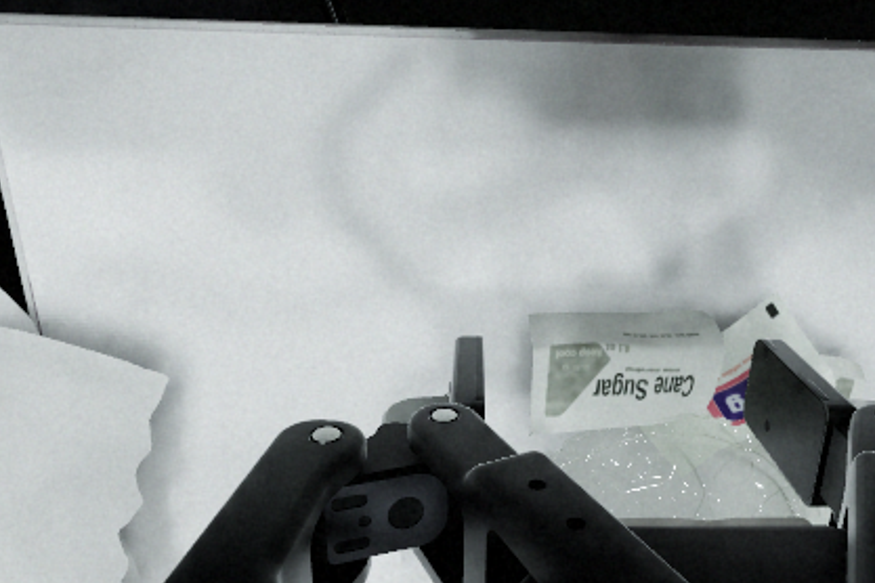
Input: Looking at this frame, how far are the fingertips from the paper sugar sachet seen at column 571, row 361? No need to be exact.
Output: I'd put it at 0.02 m.
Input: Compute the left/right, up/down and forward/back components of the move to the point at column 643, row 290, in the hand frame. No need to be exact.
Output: To get to the point at column 643, row 290: 0.01 m to the right, 0.01 m up and 0.03 m forward.
